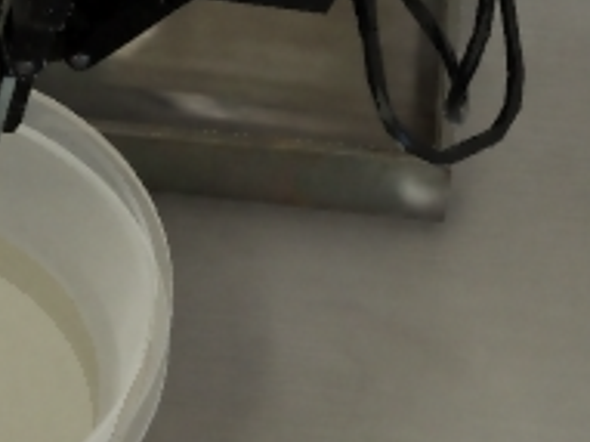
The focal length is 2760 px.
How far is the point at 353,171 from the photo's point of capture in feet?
3.792

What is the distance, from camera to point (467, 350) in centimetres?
112.6

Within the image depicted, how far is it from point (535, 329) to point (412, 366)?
56mm

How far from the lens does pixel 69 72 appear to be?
47.83 inches

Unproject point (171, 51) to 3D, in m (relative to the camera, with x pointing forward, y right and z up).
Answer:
(1.229, -0.055, 0.076)

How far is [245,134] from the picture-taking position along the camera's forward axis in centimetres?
115.2

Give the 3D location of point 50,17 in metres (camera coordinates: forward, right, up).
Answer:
(0.909, -0.080, 0.067)

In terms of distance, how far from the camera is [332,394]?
1.104 metres

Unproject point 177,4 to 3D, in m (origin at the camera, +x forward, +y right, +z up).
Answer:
(0.919, -0.039, 0.072)

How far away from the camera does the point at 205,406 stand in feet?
3.592

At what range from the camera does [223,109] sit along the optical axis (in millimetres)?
1206

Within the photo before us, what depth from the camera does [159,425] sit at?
1086mm

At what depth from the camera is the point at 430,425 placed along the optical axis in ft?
3.599
